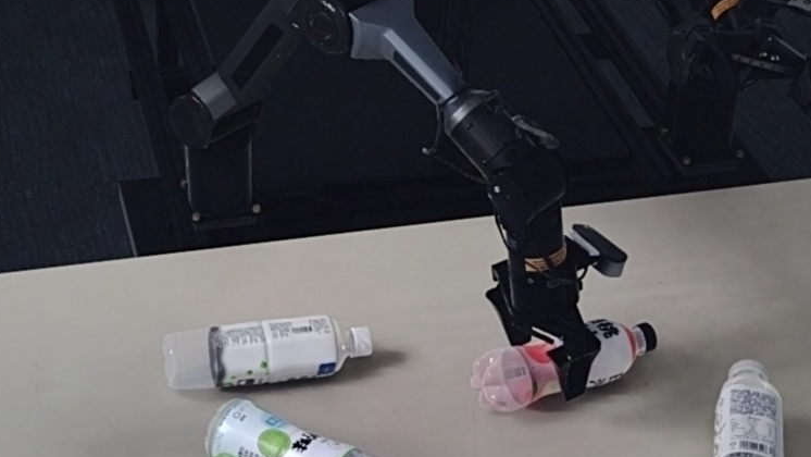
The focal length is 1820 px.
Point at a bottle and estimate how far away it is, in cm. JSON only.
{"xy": [242, 344], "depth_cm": 185.1}
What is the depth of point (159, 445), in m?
1.81
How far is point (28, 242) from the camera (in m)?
3.35
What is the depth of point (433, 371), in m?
1.92
